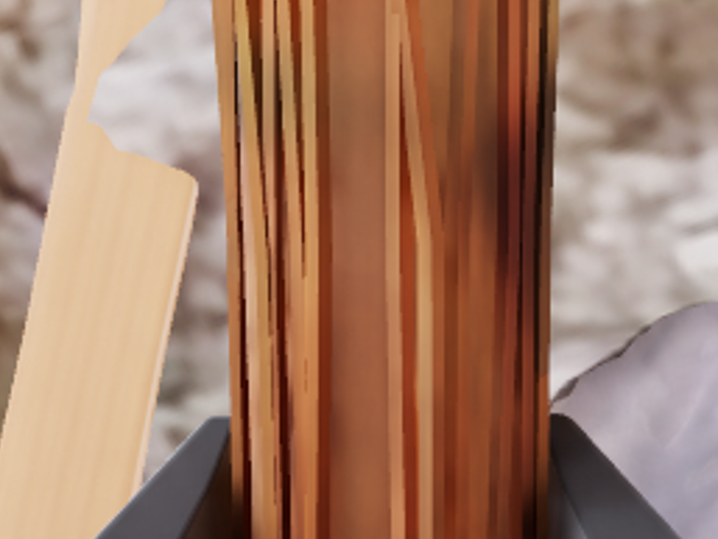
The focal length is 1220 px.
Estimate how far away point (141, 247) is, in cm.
20.6
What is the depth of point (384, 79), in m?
0.091
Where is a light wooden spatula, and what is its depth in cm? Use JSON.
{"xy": [76, 448], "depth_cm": 20.8}
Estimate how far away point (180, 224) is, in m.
0.206
